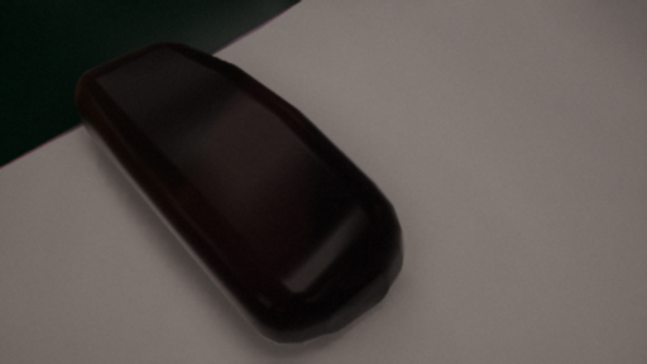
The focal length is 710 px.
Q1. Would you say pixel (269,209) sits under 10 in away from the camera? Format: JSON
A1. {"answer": true}

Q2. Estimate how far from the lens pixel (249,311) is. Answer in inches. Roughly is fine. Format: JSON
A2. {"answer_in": 6}

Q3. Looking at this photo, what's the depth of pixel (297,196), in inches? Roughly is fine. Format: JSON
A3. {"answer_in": 6}

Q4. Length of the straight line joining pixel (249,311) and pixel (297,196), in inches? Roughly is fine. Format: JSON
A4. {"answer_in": 1}

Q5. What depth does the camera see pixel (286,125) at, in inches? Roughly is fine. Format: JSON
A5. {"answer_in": 7}

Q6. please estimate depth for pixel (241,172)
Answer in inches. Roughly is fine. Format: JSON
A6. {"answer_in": 6}

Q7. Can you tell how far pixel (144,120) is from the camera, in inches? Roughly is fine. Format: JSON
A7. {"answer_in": 7}

